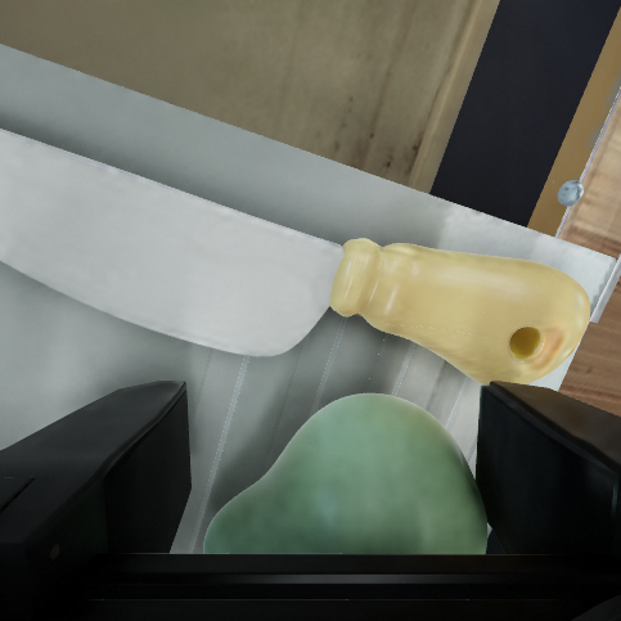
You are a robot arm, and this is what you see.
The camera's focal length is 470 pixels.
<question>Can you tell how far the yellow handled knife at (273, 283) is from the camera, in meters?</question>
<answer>0.082</answer>
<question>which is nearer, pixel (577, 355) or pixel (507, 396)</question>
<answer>pixel (507, 396)</answer>
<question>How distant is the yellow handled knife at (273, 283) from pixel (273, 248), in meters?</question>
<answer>0.006</answer>
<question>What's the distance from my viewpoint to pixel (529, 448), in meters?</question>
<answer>0.065</answer>
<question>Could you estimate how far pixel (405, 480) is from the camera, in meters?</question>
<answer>0.070</answer>
